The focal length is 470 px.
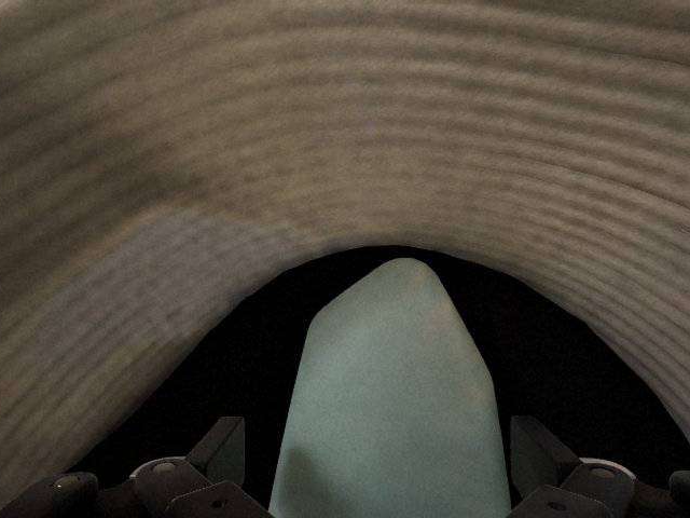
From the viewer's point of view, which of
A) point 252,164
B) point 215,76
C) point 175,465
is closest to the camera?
point 175,465

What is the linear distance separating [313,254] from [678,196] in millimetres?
145

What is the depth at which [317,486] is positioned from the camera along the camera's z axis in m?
0.16

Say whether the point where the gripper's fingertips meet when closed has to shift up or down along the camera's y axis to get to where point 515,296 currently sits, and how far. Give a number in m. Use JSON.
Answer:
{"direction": "up", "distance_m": 0.044}

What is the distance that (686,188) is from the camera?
13.4 centimetres

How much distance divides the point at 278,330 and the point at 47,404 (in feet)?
0.30

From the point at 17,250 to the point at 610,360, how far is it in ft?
0.78

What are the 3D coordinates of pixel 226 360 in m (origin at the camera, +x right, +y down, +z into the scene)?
(-0.056, 0.049, 0.225)

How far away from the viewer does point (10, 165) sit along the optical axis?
0.13 metres

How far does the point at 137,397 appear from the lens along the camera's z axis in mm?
229

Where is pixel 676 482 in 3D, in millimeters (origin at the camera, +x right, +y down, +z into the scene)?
(71, 48, 97)

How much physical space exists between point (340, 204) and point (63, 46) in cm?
10.6

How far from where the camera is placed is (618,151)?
13.5cm

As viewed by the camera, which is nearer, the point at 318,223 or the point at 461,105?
the point at 461,105

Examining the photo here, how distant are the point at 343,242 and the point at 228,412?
0.09 metres

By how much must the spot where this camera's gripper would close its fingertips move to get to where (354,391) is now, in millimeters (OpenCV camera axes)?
(-8, -14, 6)

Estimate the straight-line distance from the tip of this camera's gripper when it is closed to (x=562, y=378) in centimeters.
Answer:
9.6

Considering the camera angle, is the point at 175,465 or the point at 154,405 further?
the point at 154,405

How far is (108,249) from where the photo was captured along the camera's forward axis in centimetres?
16.4

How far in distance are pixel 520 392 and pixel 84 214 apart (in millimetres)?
184

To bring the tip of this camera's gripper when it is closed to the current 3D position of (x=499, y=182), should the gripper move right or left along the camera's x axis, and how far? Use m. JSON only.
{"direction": "right", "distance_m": 0.045}

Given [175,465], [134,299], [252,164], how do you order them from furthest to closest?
[134,299] → [252,164] → [175,465]

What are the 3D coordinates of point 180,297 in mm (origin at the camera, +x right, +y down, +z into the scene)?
(-71, 16, 203)

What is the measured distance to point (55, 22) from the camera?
0.11 m

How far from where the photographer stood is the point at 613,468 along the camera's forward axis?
0.10m

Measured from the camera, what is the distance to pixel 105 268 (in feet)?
0.55
